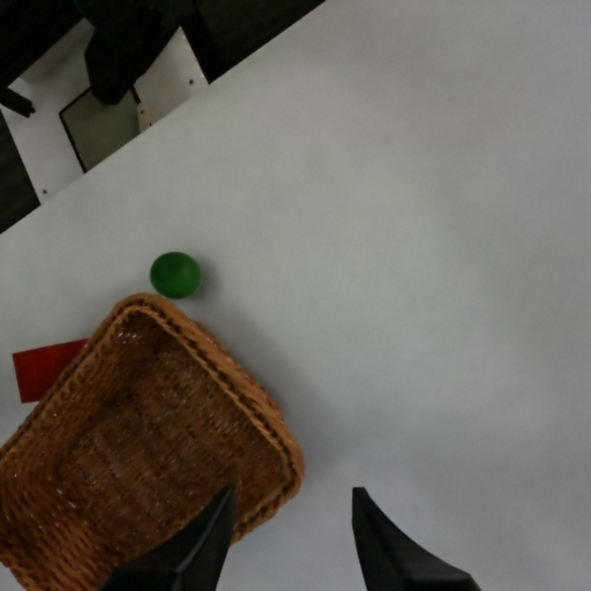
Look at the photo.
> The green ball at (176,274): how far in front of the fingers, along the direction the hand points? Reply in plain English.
The along-axis distance from the fingertips to the green ball at (176,274) works out to 3.0 in.
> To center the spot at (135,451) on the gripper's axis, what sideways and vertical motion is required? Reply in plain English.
Aligning the claw with the spot at (135,451) in the gripper's own frame takes 6.3 in left and 1.4 in down.
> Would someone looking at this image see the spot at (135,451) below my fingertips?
No.
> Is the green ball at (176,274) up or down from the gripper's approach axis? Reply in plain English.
In the gripper's own frame, the vertical direction toward the green ball at (176,274) is up.
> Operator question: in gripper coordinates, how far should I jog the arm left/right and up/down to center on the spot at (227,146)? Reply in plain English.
To line the gripper up with the spot at (227,146) in its own frame, it should move 2.5 in left and 10.4 in up.
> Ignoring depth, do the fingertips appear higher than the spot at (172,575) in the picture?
Yes.
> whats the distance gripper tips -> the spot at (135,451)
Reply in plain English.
The gap from the gripper tips to the spot at (135,451) is around 8.2 in.
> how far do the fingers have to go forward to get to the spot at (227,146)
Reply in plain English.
The spot at (227,146) lies ahead of the gripper tips, along the gripper axis, by 3.9 in.
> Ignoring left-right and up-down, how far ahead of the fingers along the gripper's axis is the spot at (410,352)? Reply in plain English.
In the gripper's forward direction, the gap from the tips to the spot at (410,352) measures 3.2 in.
